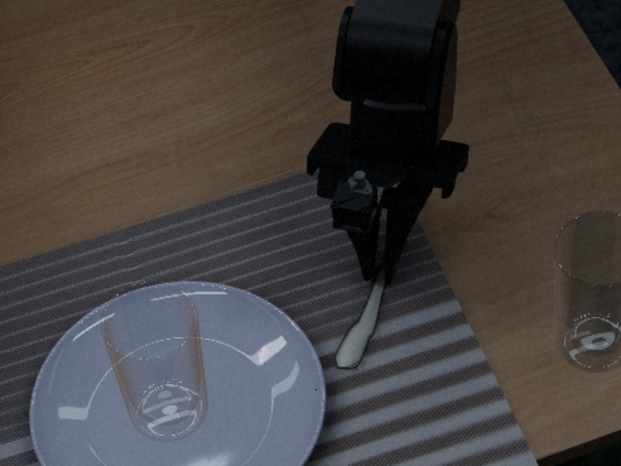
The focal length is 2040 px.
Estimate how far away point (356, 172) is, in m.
1.322
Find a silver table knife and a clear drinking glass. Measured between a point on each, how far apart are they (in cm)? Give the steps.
Silver table knife: at (357, 344), depth ≈ 142.8 cm
Clear drinking glass: at (160, 328), depth ≈ 137.4 cm
Difference across the image ≈ 13.6 cm
Depth difference = 142.8 - 137.4 = 5.4 cm
Total distance = √(difference across the image² + depth difference²) = √(13.6² + 5.4²) = 14.6 cm
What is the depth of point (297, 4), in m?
1.639
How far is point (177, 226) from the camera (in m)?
1.510
